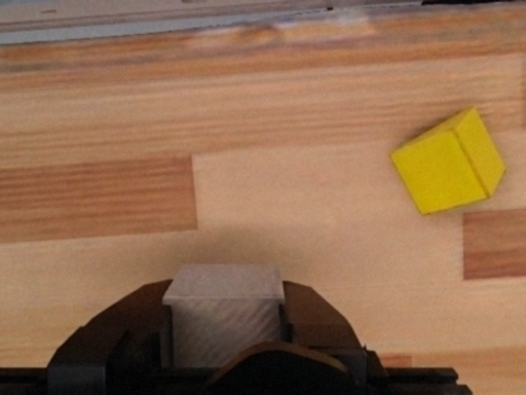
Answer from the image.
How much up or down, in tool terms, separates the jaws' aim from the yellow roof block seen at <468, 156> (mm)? 44 mm up
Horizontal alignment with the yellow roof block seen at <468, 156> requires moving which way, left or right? right
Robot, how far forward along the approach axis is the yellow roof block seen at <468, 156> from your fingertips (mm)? 33 mm
